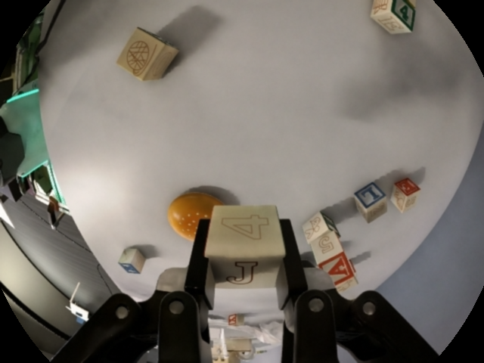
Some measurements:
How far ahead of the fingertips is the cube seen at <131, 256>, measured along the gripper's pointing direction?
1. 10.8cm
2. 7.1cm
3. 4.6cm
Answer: 2. 7.1cm
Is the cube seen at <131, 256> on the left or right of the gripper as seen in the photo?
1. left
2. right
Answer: 1. left
